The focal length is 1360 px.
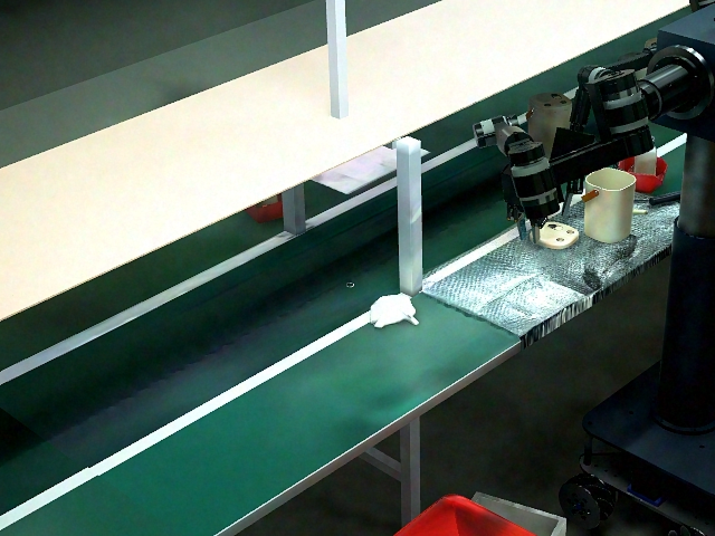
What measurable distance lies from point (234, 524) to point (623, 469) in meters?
1.43

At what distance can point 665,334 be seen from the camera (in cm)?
348.4

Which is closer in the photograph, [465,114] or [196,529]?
[196,529]

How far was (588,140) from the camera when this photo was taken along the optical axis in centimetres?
345.2

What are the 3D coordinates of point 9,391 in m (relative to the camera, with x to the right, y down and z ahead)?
(-0.765, 0.271, 2.982)

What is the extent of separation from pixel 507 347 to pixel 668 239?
0.65m

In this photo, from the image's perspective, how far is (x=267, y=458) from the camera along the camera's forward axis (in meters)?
2.74

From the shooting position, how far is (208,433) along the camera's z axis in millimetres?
2814

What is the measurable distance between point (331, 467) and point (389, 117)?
89.5 cm

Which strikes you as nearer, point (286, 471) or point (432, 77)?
point (286, 471)

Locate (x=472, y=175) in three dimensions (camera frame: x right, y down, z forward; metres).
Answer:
(0.325, -0.261, 3.847)

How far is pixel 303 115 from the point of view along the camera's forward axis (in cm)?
321.6

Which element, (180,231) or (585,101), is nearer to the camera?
(180,231)

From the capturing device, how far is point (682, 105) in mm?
3005

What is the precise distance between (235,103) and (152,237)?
0.68m

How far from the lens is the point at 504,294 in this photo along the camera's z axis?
3231mm

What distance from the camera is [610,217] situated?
11.154ft
